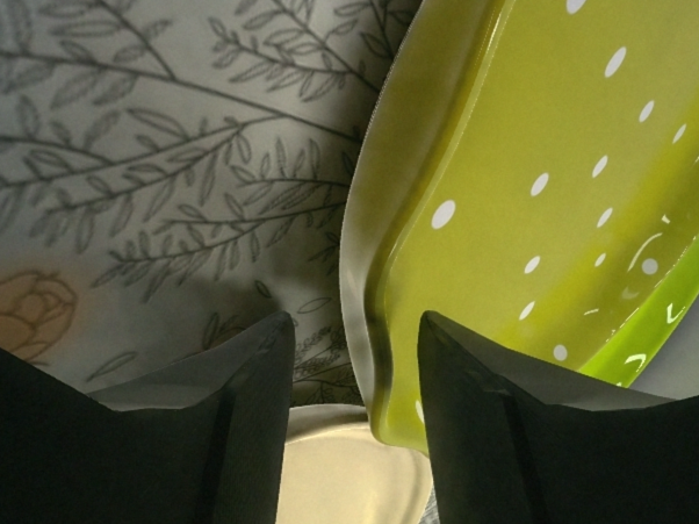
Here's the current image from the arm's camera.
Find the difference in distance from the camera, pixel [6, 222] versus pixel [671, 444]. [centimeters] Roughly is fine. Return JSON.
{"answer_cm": 4}
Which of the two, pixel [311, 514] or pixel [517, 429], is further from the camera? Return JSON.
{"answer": "pixel [311, 514]"}
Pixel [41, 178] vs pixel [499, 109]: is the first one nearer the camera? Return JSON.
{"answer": true}
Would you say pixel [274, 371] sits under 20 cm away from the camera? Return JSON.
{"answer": true}
